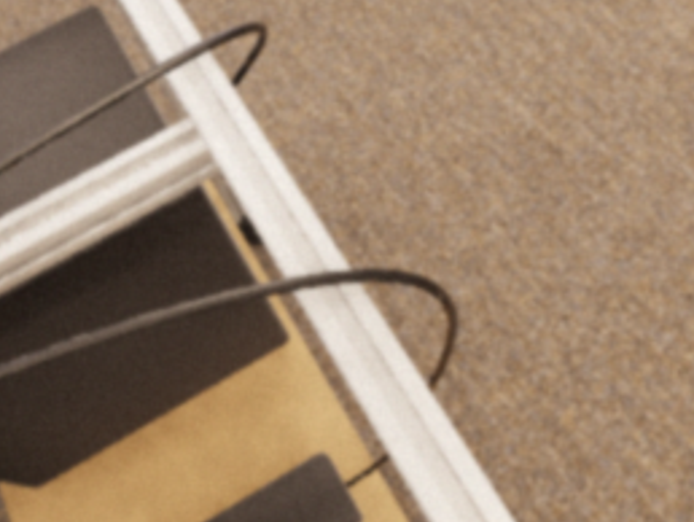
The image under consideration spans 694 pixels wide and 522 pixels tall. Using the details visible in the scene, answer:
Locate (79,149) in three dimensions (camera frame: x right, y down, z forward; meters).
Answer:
(-0.146, -0.060, 0.359)

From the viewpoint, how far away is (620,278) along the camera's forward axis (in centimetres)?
76.0

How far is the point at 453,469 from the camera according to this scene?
0.628ft

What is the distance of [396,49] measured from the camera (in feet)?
3.025

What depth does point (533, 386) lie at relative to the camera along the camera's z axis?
2.366 feet

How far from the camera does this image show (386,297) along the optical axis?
0.778 m

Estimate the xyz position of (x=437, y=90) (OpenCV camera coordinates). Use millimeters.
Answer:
(116, -226, 888)

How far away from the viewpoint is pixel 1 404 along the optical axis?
16.09 inches

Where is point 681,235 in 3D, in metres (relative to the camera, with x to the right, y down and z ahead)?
(0.379, -0.029, 0.774)

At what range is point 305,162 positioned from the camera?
0.863m

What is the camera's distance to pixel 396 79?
2.959 ft

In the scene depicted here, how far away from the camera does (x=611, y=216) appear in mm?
791
